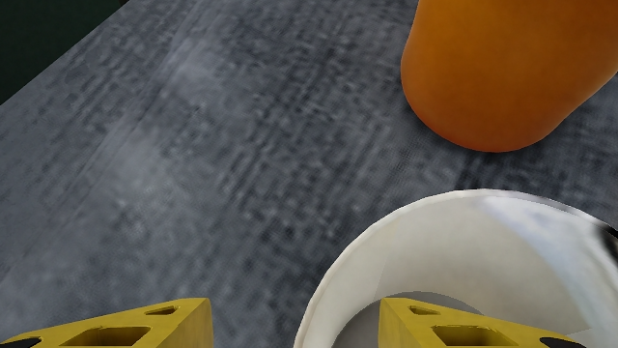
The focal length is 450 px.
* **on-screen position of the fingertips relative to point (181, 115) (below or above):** Below.
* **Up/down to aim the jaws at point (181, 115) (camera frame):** Up.
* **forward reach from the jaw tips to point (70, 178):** 4.6 inches.
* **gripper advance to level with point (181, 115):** 5.7 inches.
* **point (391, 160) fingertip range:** 5.5 inches.
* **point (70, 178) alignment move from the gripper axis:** Left 4.4 inches, then down 0.4 inches.
